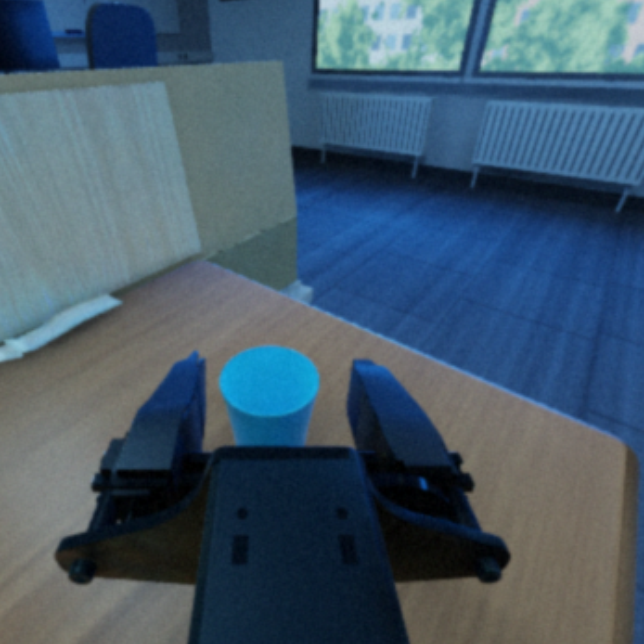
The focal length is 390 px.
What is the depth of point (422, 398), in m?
0.230
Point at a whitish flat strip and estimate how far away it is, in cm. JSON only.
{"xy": [54, 327], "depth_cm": 28.8}
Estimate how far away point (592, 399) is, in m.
1.233
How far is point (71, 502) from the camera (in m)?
0.180
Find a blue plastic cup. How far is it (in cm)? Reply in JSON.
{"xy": [268, 416], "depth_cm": 15.2}
